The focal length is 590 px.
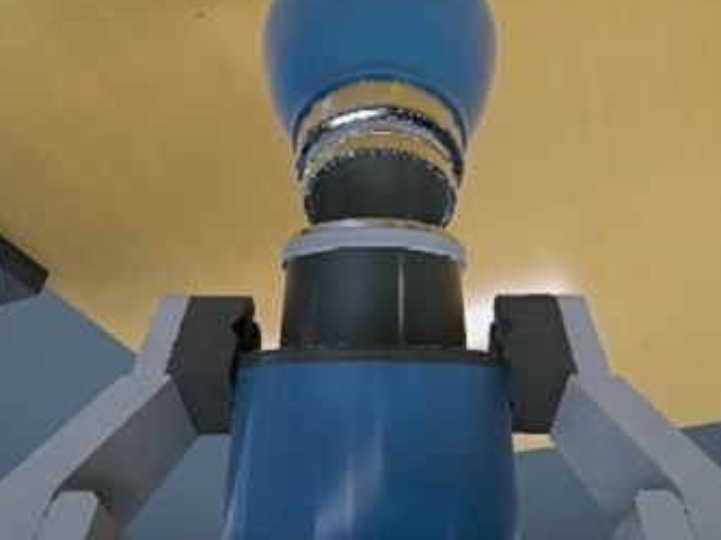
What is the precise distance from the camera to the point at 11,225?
0.496 meters

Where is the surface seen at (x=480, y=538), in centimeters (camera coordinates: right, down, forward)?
(1.5, 3.2, 7.7)

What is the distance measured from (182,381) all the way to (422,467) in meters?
0.039

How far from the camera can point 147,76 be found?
37.6 cm

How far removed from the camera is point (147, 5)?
0.336m

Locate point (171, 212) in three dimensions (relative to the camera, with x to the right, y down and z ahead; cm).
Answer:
(-15.1, -4.9, 47.9)

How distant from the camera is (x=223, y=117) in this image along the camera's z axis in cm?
40.1

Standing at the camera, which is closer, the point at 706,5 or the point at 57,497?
the point at 57,497

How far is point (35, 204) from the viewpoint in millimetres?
475

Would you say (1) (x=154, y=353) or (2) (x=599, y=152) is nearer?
(1) (x=154, y=353)

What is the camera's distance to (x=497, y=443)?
0.083 metres

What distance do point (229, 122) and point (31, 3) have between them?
0.133 m

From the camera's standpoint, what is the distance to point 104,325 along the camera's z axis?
61.3cm

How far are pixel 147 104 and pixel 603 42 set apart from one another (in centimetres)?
30.1

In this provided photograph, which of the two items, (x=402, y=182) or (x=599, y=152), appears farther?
(x=599, y=152)

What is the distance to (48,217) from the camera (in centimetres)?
48.7

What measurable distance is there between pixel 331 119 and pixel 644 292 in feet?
1.683

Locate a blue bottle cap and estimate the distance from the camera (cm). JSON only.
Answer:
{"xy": [344, 437], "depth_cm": 7.6}
